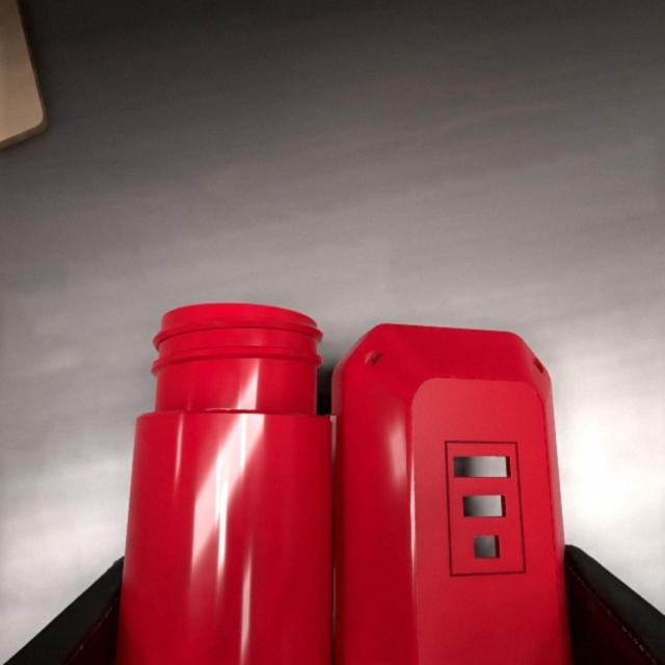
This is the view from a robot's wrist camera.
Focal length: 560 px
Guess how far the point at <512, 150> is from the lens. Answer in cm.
14.8 cm.
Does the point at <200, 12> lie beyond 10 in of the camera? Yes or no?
No.
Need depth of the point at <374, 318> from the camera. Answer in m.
0.135 m.
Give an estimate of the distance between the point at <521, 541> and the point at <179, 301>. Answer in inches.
3.6 in.
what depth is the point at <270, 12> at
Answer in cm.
16.1 cm.
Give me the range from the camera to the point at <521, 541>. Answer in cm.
8.8 cm.
